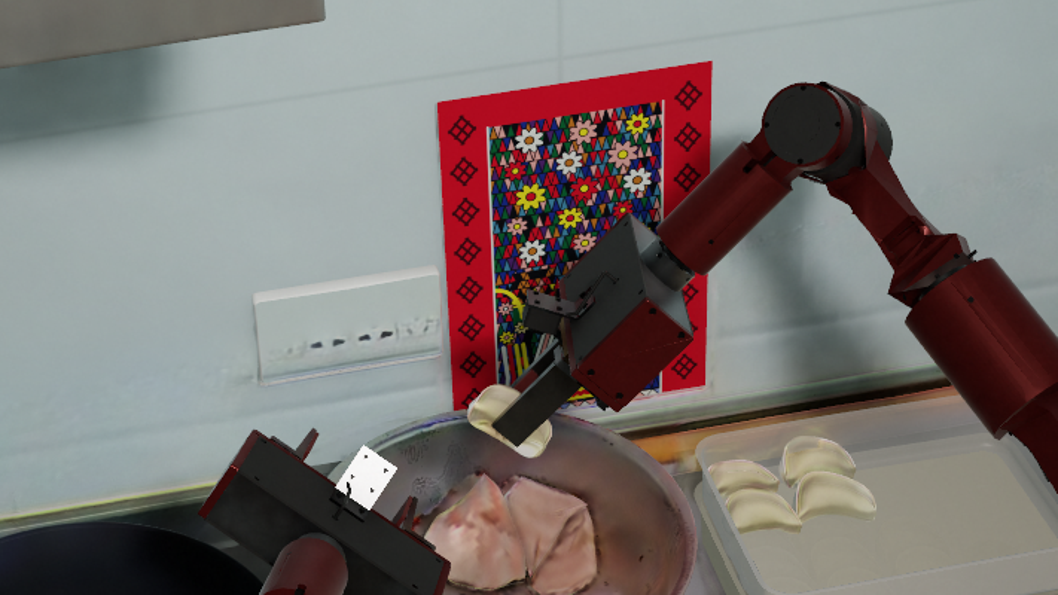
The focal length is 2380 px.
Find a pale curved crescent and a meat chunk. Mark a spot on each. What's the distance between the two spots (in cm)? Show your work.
Pale curved crescent: at (810, 505), depth: about 192.1 cm
Meat chunk: at (460, 534), depth: about 194.7 cm
Difference across the image: about 28.2 cm
Depth difference = 194.7 - 192.1 = 2.6 cm
Total distance = sqrt(difference across the image^2 + depth difference^2) = sqrt(28.2^2 + 2.6^2) = 28.3 cm
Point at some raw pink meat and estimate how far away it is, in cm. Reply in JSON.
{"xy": [573, 539], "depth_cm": 195.6}
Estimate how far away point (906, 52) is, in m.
1.922
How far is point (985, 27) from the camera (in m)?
1.921
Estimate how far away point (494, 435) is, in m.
1.671
